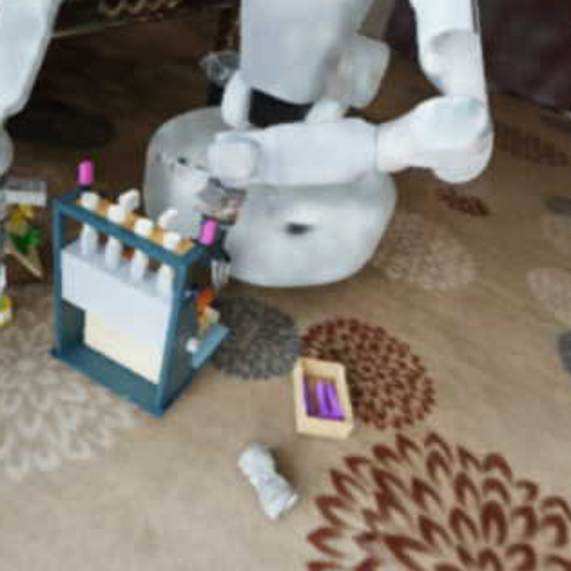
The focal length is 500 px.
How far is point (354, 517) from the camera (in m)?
0.83
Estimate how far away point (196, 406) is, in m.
0.92
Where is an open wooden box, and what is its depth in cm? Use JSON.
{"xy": [329, 372], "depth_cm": 104.3}
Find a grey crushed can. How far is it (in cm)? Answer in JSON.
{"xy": [270, 488], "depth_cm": 78.0}
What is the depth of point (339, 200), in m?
1.11
